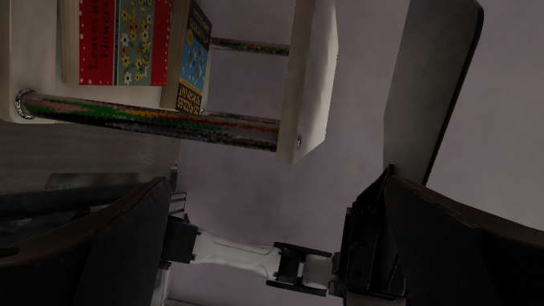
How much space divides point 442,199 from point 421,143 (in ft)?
0.433

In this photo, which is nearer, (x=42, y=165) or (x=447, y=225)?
(x=447, y=225)

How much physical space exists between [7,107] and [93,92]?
0.410 feet

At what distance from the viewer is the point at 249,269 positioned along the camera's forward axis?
26.25 inches

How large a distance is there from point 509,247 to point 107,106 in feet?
1.165

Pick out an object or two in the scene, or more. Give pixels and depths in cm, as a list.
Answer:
- red book (130, 33): 49.7 cm
- black clipboard (421, 114): 25.1 cm

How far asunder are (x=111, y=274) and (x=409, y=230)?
0.316 ft

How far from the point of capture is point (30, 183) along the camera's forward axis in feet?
1.600

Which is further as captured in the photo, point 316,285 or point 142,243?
point 316,285

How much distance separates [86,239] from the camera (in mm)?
86

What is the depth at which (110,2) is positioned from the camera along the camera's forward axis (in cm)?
45.3

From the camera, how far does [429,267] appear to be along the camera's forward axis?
0.108m

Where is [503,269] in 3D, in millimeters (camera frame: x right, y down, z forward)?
(51, 26, 75)

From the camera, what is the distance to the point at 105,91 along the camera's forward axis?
50.2 centimetres

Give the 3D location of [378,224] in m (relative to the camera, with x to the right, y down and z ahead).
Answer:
(0.104, 0.070, 0.339)

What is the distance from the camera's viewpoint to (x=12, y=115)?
1.197 ft

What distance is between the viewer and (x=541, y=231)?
80 mm

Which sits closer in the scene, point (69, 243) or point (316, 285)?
point (69, 243)
